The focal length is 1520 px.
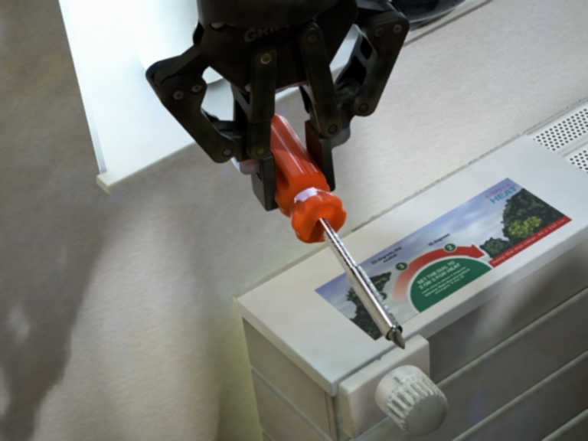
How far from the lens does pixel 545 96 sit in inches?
51.11

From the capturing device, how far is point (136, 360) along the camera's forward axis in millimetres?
1151

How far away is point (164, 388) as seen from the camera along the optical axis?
1.184 meters

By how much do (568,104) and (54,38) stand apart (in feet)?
1.739

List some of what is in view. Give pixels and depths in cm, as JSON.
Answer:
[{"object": "red screwdriver", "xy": [295, 192], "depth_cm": 79.7}]

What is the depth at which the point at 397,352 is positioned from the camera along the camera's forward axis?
44.01 inches

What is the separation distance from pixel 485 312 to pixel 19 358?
35.7 cm

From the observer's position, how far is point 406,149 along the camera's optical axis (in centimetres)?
122.2

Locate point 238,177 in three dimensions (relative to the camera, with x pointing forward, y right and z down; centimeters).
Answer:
(112.2, -4.1, -3.2)

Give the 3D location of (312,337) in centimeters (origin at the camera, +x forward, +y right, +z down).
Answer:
(113.4, 1.4, 8.7)

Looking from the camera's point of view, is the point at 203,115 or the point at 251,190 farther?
the point at 251,190

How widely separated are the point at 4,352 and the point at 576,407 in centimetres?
52.4

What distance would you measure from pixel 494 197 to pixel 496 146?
7.0 centimetres

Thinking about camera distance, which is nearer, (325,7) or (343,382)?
(325,7)

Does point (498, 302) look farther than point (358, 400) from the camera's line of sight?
Yes

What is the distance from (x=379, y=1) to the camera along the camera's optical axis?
0.779 m

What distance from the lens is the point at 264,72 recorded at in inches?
29.48

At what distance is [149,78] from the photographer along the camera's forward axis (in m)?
0.752
